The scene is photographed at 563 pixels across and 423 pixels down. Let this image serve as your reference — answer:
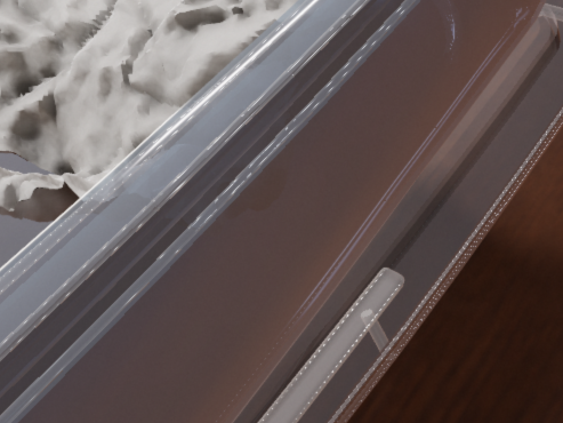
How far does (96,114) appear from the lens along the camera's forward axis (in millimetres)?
168

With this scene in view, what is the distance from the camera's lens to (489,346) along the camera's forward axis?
7.83 inches

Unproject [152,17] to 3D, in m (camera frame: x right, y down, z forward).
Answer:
(-0.020, -0.030, 0.165)

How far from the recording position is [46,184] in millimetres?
151

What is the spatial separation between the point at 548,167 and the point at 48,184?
0.395ft

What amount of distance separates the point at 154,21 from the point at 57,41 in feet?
0.08

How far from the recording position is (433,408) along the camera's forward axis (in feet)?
0.62

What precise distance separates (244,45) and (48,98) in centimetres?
4.6

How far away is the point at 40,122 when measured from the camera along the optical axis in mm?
180

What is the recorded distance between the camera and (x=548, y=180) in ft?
0.76

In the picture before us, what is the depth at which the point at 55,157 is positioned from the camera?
0.18 meters

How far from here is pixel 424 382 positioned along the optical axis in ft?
0.63

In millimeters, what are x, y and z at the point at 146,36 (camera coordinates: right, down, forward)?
(-21, -27, 165)

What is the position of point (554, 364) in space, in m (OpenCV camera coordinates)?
(0.048, 0.027, 0.198)

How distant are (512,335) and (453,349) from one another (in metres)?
0.01

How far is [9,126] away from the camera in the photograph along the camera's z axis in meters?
0.18
